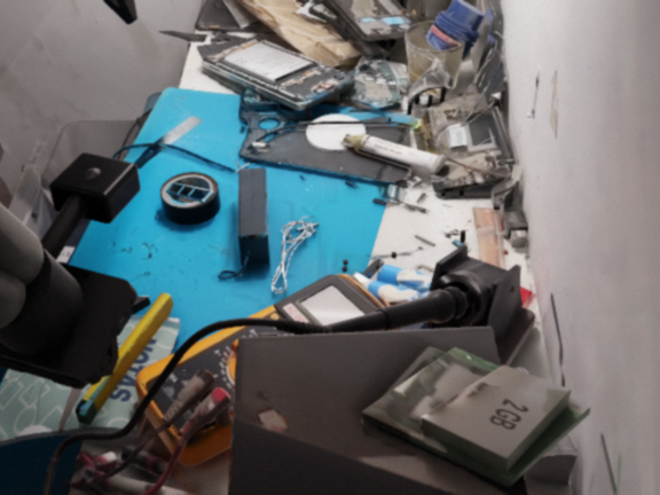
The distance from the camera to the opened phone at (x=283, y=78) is 0.994 meters.
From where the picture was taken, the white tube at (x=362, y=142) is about 0.909 meters away.
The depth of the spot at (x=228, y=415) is 0.650 meters.
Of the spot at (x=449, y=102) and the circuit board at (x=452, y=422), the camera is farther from the spot at (x=449, y=102).
